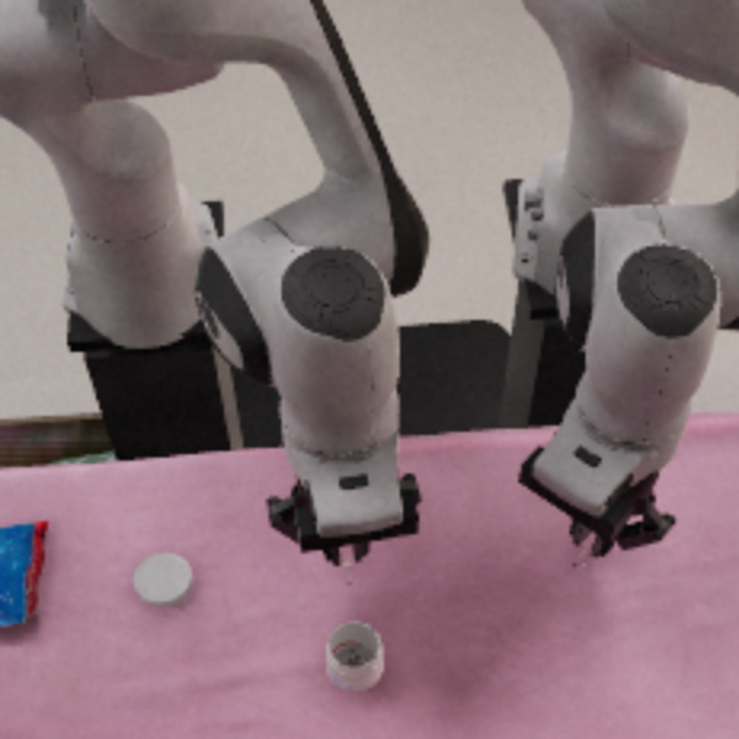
The white jar near x=363, y=638 appears at a camera distance of 1038 millimeters.
The surface at x=539, y=631 is at a depth of 1064 millimeters.
The estimated depth of the surface at x=113, y=155 from the camera is 1108 millimeters.
The vector from the surface at x=84, y=151 to the white jar near x=363, y=638 has a length of 504 millimeters.
The range from the camera to the surface at x=84, y=151 is 1090 millimeters.
Relative to the camera, the surface at x=663, y=1 sits at a depth of 770 millimeters.
The direct distance between the surface at x=663, y=1 and the surface at x=657, y=260 works out to 169 millimeters.
The distance from the camera to the surface at x=699, y=532 is 1131 millimeters.
